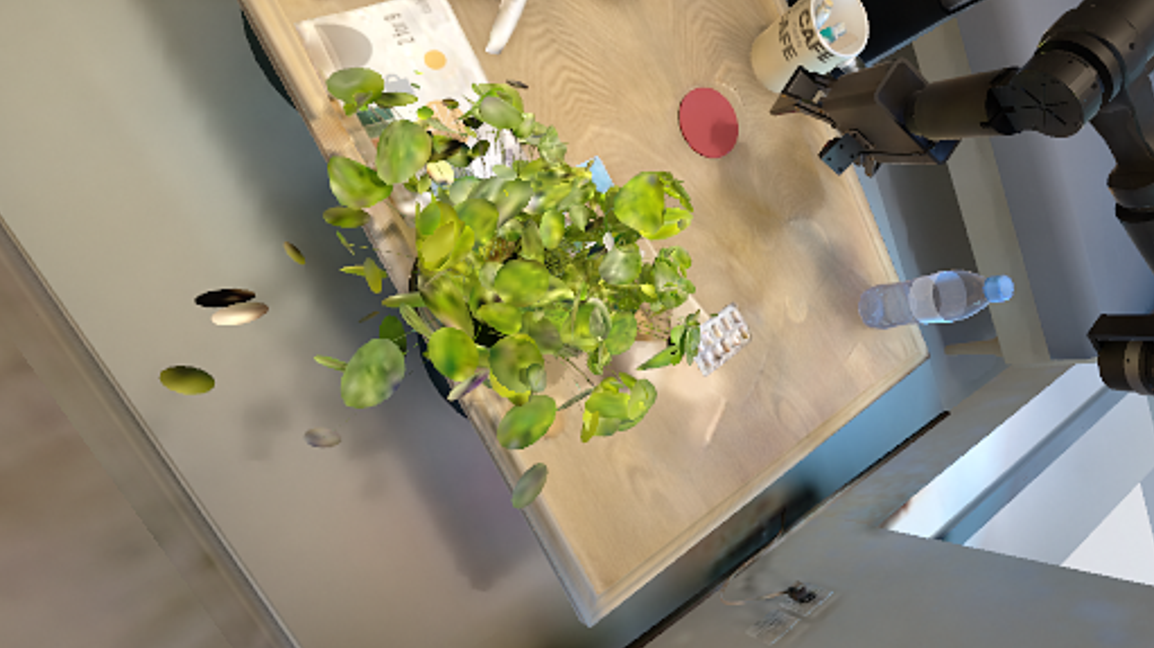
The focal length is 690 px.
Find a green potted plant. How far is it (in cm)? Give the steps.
Location: (500, 281)
Edge pixels: (505, 449), (512, 79)
Size in pixels = √((512 - 505)² + (449 - 79)²) = 370 px
Real size ≈ 31.0 cm
Distance from the camera = focal length · real size / size in pixels = 690 · 31.0 / 370 = 57.8 cm
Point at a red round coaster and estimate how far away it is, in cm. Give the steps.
Location: (698, 111)
Edge pixels: (707, 88), (707, 158)
Size in pixels = 158 - 88 = 70 px
Real size ≈ 8.9 cm
Distance from the camera = focal length · real size / size in pixels = 690 · 8.9 / 70 = 87.7 cm
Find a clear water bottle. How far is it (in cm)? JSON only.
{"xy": [927, 294], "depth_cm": 88.8}
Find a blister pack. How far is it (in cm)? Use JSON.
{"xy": [714, 346], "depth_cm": 87.0}
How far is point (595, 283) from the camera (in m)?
0.64
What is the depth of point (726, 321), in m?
0.88
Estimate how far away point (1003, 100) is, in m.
0.49
